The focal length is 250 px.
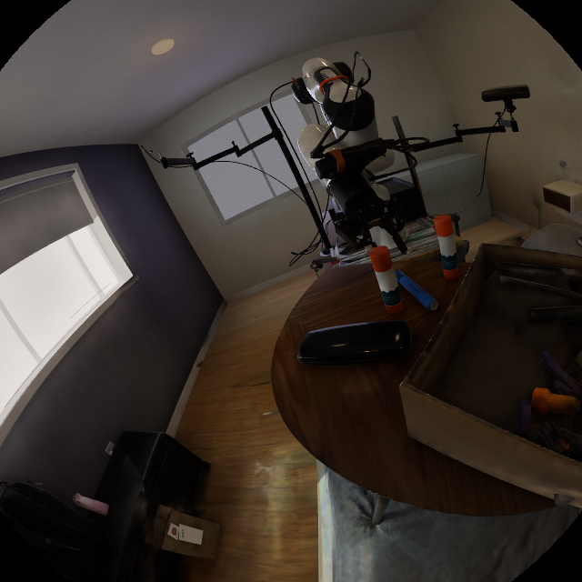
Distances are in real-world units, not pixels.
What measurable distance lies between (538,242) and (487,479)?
848 mm

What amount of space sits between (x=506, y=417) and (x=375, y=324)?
0.671ft

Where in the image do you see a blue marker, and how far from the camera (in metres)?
(429, 300), 0.319 metres

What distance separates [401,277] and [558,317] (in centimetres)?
26.9

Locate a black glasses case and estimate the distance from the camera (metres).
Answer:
(334,351), 0.313 metres

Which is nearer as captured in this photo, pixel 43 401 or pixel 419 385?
pixel 419 385

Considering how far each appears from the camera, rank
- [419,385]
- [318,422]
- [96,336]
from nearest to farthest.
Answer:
[419,385]
[318,422]
[96,336]

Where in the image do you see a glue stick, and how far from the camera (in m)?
(392, 302), 0.347 m

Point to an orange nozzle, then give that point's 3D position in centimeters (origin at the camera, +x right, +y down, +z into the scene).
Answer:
(537, 404), at (19.0, 8.7, 11.1)

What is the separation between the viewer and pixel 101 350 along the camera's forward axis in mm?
1319

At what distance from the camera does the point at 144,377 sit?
1.60 metres

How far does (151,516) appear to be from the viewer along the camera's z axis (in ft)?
2.36

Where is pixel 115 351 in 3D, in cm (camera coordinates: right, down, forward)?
(-123.4, 42.4, 143.0)

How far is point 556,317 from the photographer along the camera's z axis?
0.461 feet

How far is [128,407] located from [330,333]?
170.7 cm

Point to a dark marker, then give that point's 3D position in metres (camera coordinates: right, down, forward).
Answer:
(547, 316), at (0.242, 0.024, 0.147)

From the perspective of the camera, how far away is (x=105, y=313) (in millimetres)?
1461

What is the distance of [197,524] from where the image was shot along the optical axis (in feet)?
2.54

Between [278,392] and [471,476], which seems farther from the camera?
[278,392]

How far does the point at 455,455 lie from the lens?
147mm

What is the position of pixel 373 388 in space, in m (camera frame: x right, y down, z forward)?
(0.098, 0.116, 0.273)

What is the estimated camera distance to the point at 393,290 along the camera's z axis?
0.34 m

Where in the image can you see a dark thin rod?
(515, 269)
